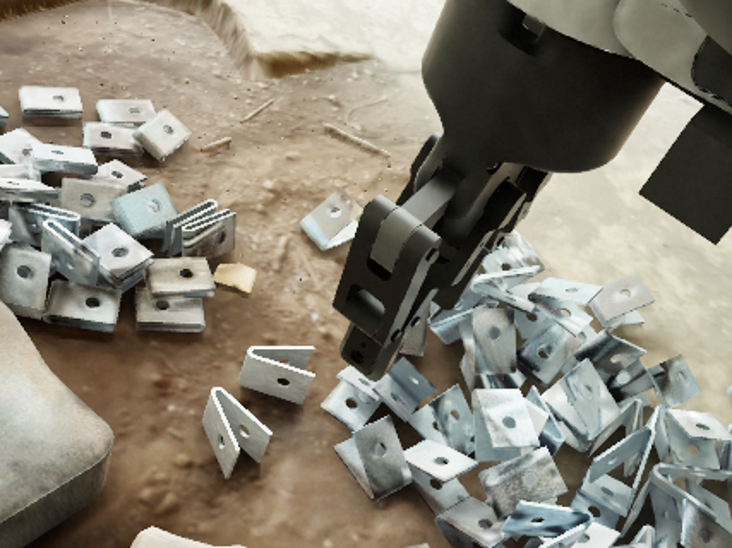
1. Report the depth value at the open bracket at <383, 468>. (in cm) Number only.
49.8
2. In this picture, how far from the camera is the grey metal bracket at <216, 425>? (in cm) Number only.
47.7
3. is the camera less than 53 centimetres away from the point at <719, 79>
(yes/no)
Yes.
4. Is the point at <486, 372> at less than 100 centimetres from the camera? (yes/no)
Yes.
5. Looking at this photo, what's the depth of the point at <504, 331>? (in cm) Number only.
55.5
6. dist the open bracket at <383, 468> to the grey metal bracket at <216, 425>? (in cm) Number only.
9.9
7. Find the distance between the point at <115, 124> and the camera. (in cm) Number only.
65.1
